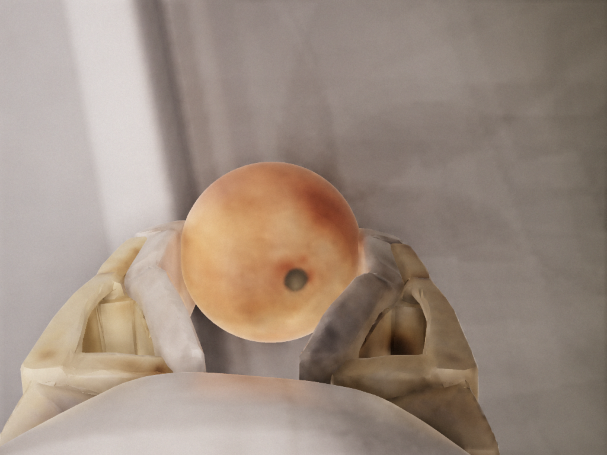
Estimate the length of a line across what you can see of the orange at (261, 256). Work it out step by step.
Physical span ≈ 5.2 cm
Edges: (211, 320), (324, 179)
Span in pixels = √((324 − 211)² + (320 − 179)²) = 181 px
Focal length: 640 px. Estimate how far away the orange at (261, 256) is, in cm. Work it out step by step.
Depth = focal length × physical span / span in pixels = 640 × 5.2 / 181 = 18.4 cm
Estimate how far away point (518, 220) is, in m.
0.239
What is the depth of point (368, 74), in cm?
23.9
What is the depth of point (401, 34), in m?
0.238
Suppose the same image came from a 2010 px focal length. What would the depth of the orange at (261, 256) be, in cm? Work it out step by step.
Depth = focal length × physical span / span in pixels = 2010 × 5.2 / 181 = 57.7 cm
